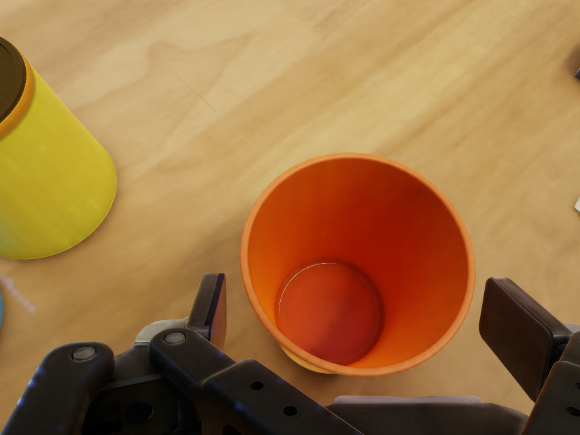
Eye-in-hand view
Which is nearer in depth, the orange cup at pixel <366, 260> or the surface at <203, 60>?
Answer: orange cup at pixel <366, 260>
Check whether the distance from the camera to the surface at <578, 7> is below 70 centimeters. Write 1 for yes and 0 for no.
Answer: 1
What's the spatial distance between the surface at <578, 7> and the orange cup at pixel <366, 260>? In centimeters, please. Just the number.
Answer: 25.8
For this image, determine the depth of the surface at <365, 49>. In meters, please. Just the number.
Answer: 0.305
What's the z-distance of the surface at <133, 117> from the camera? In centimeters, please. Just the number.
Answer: 27.5
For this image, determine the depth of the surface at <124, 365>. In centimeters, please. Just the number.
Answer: 10.7
